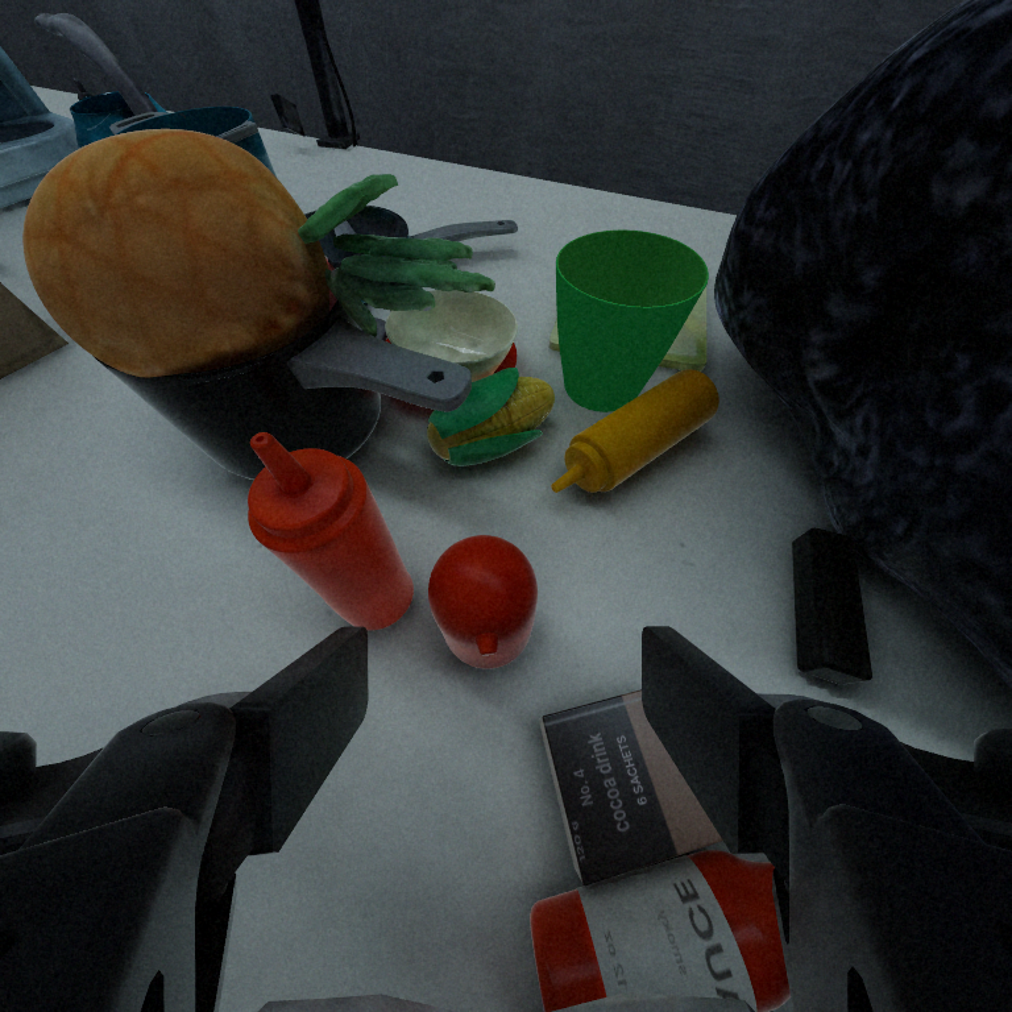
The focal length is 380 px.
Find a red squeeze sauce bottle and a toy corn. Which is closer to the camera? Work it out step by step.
Red squeeze sauce bottle: at (343, 539), depth ≈ 11.0 cm
Toy corn: at (507, 395), depth ≈ 20.2 cm
Comparison: 11.0 < 20.2
Answer: red squeeze sauce bottle
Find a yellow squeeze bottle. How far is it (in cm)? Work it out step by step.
Pixel: (689, 393)
Edges: (616, 409), (649, 462)
Apparent size = √((649 - 616)² + (462 - 409)²) = 62 px
True size ≈ 3.4 cm
Distance from the camera = focal length × true size / apparent size = 380 × 3.4 / 62 = 20.8 cm
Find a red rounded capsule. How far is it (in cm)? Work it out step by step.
Pixel: (478, 633)
Edges: (429, 602), (537, 602)
Apparent size = 537 - 429 = 108 px
True size ≈ 3.8 cm
Distance from the camera = focal length × true size / apparent size = 380 × 3.8 / 108 = 13.4 cm
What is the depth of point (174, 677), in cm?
17.0
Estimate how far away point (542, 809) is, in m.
0.143
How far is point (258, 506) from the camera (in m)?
0.104
